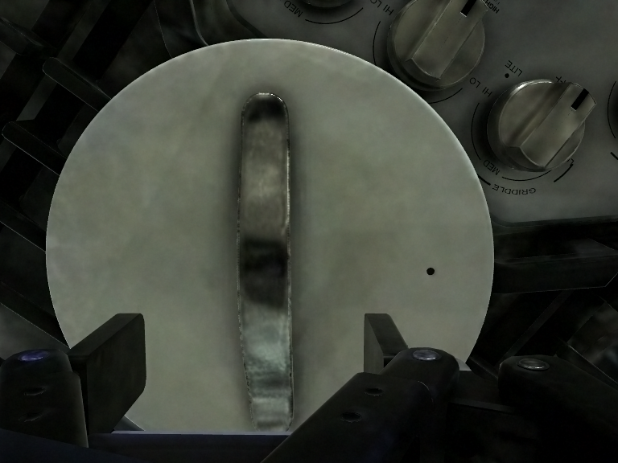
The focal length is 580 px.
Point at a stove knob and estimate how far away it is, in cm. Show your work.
Position in the image: (435, 53)
Edge pixels: (387, 45), (484, 45)
Span in the image = 484 - 387 = 97 px
Physical span ≈ 4.3 cm
Distance from the camera = focal length * physical span / span in the image = 580 * 4.3 / 97 = 25.7 cm
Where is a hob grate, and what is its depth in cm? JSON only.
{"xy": [63, 107], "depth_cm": 28.1}
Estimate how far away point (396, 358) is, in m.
0.109
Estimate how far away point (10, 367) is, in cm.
10.4
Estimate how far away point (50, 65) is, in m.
0.252
